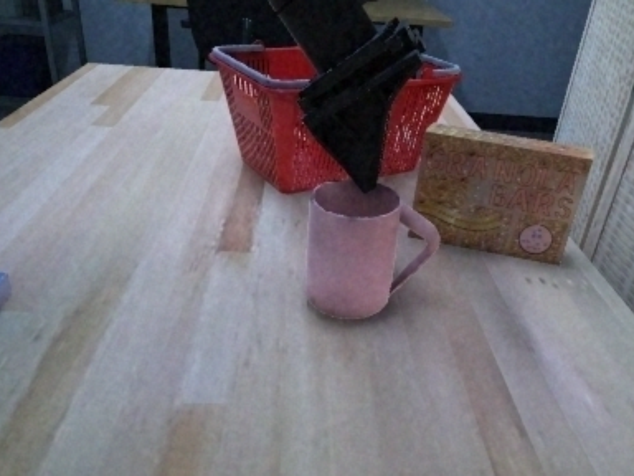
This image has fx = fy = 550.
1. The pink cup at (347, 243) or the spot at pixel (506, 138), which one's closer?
The pink cup at (347, 243).
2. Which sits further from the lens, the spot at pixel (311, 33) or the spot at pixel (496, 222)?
The spot at pixel (496, 222).
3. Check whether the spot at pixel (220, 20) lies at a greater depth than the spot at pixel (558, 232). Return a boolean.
True
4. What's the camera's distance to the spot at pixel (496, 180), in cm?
55.4 centimeters.
